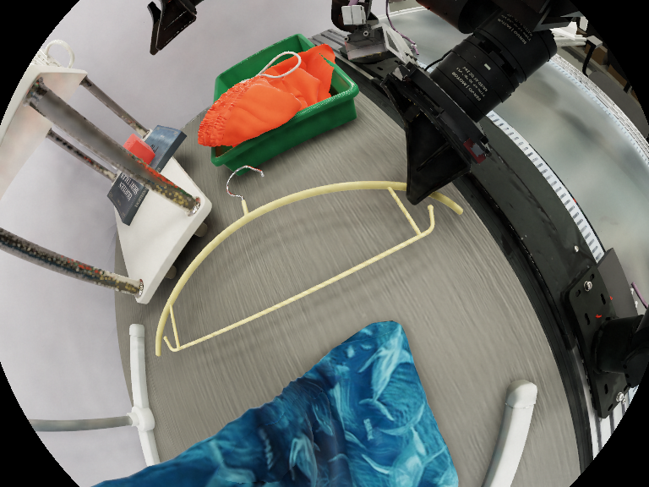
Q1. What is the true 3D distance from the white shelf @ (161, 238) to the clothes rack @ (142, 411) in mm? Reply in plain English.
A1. 331 millimetres

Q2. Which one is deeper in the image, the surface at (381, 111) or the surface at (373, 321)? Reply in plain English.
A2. It's the surface at (381, 111).

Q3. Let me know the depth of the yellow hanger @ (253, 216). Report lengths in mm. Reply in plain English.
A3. Roughly 269 millimetres.

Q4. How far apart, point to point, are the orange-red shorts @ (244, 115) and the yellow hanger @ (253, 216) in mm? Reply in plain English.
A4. 142 millimetres

